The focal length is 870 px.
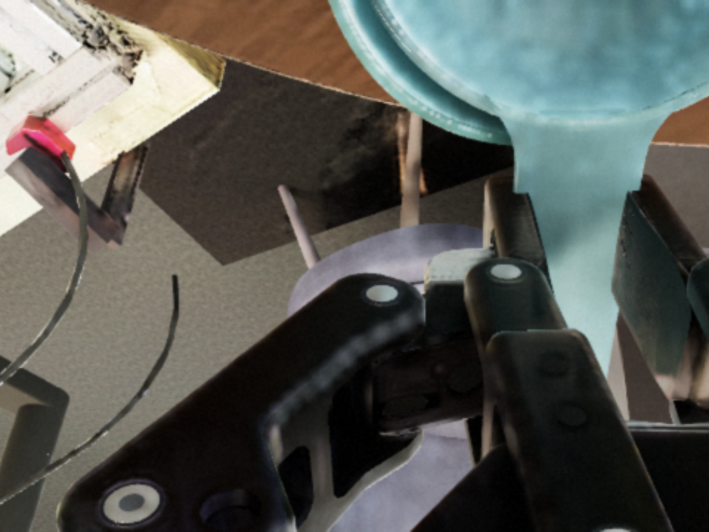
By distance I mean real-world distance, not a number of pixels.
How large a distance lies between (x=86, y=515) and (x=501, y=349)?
0.158ft

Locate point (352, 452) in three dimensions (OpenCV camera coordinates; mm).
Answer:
(0, 27, 125)

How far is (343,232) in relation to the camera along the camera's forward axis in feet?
6.362

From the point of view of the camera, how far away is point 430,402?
123 mm

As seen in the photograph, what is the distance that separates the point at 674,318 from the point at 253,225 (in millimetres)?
1831

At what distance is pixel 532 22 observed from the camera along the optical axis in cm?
16.6

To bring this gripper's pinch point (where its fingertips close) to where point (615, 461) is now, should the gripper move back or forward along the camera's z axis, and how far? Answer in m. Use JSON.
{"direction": "back", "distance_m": 0.087}

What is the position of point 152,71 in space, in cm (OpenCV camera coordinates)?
(-12.9, -12.4, 55.4)

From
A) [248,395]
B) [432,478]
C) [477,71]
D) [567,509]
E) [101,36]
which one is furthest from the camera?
[432,478]

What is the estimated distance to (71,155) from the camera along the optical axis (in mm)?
549

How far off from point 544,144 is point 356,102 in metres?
1.520

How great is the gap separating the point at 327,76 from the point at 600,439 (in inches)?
6.60

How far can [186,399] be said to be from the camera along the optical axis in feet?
0.331

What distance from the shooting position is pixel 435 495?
1.627 metres

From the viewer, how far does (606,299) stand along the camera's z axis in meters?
0.167

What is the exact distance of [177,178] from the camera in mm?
1836

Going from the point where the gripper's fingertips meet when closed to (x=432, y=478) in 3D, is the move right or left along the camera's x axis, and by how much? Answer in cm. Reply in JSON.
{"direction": "right", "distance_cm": 10.7}

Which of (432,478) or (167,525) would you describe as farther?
(432,478)

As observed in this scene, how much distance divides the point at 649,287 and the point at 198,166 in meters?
1.716

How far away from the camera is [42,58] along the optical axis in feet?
1.654

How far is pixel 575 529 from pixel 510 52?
0.110 meters

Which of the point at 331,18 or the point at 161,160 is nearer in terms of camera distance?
the point at 331,18

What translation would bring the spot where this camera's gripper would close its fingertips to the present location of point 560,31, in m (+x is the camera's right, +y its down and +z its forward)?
(-0.001, -0.036, -0.003)

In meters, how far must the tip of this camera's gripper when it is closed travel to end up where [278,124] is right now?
1.565

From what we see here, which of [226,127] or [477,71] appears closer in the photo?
[477,71]

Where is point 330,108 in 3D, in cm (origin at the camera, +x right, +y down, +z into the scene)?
(-4.7, -30.1, 165.8)

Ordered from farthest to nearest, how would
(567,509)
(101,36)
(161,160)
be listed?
1. (161,160)
2. (101,36)
3. (567,509)
